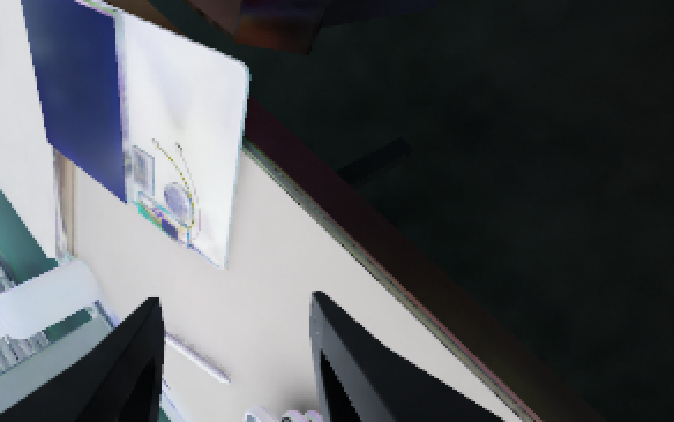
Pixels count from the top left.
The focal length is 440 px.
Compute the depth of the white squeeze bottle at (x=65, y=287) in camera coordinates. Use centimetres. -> Close to 45 cm.
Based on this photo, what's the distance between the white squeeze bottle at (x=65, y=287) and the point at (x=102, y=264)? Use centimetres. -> About 6 cm apart.
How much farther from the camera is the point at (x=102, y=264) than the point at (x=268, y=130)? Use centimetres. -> Estimated 18 cm.
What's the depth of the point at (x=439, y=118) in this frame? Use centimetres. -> 98 cm.
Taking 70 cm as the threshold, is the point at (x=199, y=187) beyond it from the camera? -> no
